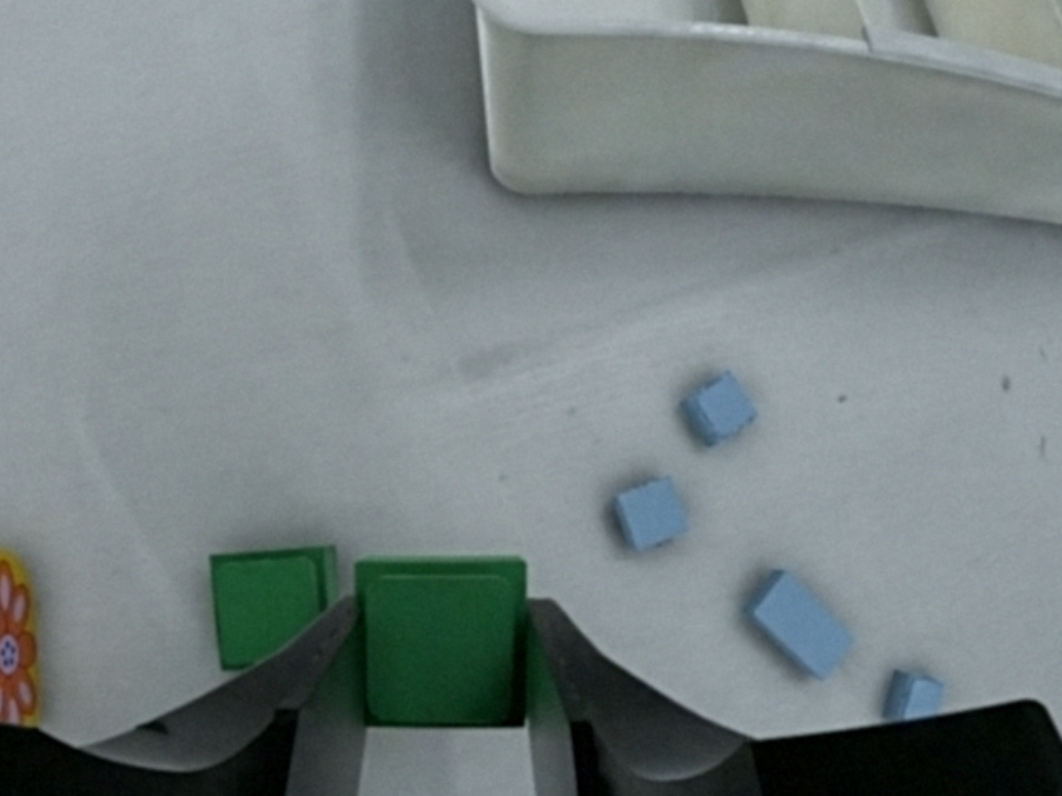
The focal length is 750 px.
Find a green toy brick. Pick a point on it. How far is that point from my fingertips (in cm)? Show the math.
Where the fingertips would meet: pixel (441, 590), depth ≈ 14.2 cm
Green toy brick: pixel (438, 628), depth ≈ 13.1 cm
Forward = object depth − fingertip depth = 13.1 − 14.2 = -1.1 cm
Right of the fingertips ≈ 0.0 cm
Down from the fingertips ≈ 0.5 cm
Distance = √(forward² + right² + down²) = √((-1.1)² + 0.0² + 0.5²) = 1.2 cm
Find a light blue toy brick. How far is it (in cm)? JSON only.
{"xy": [715, 413], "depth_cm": 19.9}
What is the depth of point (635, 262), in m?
0.21
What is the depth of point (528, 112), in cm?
16.4
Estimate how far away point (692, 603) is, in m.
0.21
